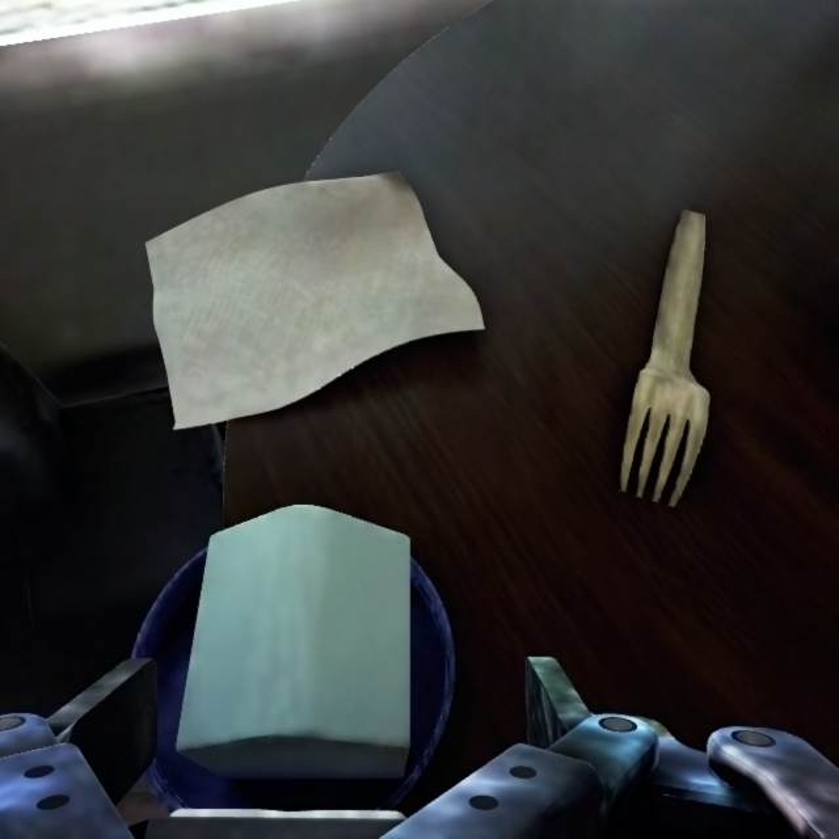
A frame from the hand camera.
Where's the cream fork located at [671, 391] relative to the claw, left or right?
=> Right
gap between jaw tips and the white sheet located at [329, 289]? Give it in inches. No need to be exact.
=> Approx. 7 in
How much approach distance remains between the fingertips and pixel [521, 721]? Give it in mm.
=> Approx. 51 mm
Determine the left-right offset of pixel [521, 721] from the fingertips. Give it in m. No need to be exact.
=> Right 0.05 m
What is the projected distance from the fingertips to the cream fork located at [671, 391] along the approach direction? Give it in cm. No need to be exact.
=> Approx. 10 cm
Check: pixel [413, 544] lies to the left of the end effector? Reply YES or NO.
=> NO
